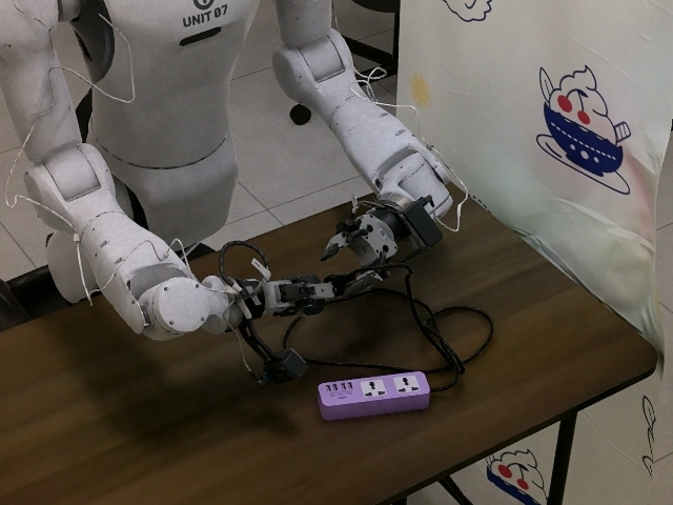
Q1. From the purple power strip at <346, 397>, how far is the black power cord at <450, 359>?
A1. around 0.17 meters

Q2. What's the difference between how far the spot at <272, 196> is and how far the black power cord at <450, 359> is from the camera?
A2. around 1.64 meters

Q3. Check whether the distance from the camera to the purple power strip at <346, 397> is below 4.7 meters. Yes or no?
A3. yes

